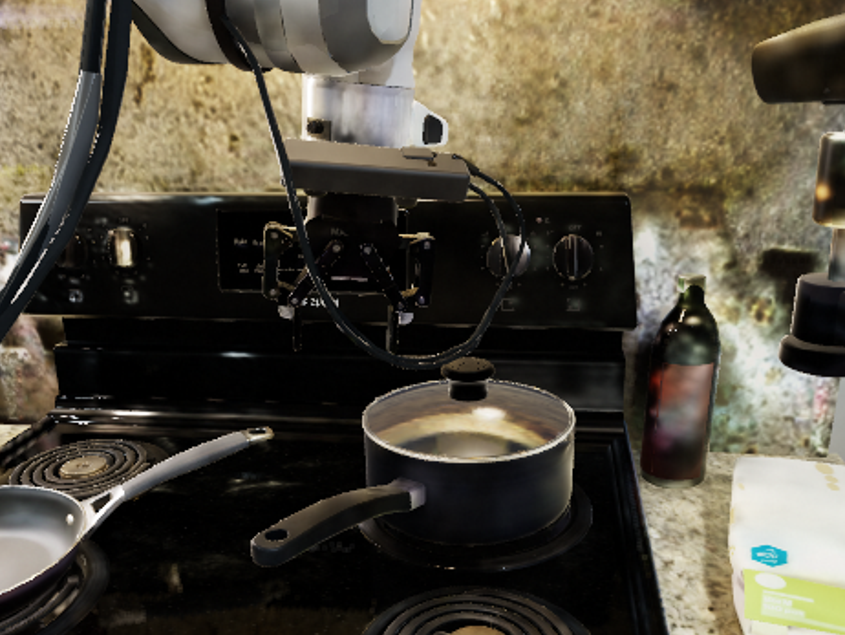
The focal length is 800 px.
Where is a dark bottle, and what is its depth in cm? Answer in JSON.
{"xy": [673, 429], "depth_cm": 93.9}
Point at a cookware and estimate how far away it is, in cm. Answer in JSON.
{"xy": [421, 421], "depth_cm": 73.4}
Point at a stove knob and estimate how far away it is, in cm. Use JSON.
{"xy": [578, 258], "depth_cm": 89.9}
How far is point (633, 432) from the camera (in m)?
1.07
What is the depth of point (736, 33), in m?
0.89
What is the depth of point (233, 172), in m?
1.03
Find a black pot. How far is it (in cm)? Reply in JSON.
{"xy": [461, 498], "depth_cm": 70.0}
